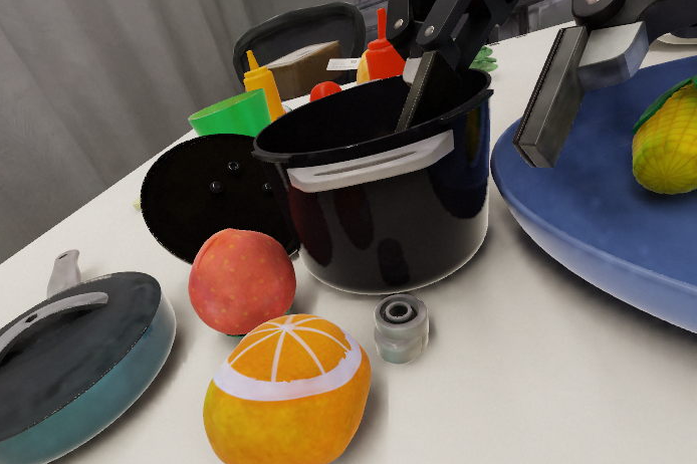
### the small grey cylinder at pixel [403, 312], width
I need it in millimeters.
About 22 millimeters.

